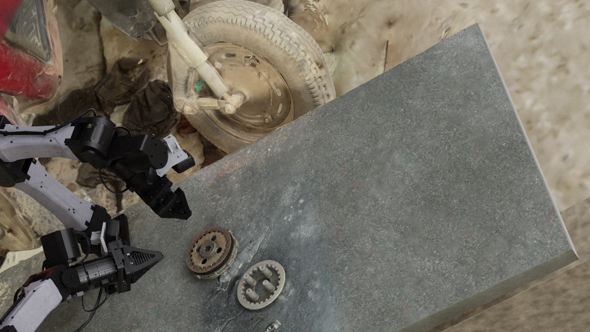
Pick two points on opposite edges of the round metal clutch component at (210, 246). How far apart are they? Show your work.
Actual span ≈ 11.0 cm
Edges: (189, 268), (227, 230)
Span in pixels = sqrt((227 - 189)^2 + (268 - 230)^2) = 54 px
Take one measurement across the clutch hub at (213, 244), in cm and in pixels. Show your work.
Actual span ≈ 8.6 cm
Edges: (194, 264), (224, 234)
Span in pixels = sqrt((224 - 194)^2 + (264 - 234)^2) = 42 px
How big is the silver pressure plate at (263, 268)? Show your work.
Actual span ≈ 11.0 cm
Edges: (241, 304), (280, 265)
Span in pixels = sqrt((280 - 241)^2 + (304 - 265)^2) = 55 px
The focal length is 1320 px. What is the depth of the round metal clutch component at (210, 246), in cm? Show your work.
Distance = focal length * actual span / span in pixels = 1320 * 11.0 / 54 = 268.9 cm
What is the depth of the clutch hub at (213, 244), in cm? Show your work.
Distance = focal length * actual span / span in pixels = 1320 * 8.6 / 42 = 270.3 cm
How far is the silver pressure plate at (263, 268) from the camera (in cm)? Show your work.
Distance = focal length * actual span / span in pixels = 1320 * 11.0 / 55 = 264.0 cm
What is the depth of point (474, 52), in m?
2.69
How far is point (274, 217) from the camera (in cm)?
272.2
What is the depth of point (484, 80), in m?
2.63
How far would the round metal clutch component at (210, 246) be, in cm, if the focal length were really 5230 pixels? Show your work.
Distance = focal length * actual span / span in pixels = 5230 * 11.0 / 54 = 1065.4 cm
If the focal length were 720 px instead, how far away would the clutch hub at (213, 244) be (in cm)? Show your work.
Distance = focal length * actual span / span in pixels = 720 * 8.6 / 42 = 147.4 cm
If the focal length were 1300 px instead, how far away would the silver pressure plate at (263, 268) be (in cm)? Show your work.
Distance = focal length * actual span / span in pixels = 1300 * 11.0 / 55 = 260.0 cm
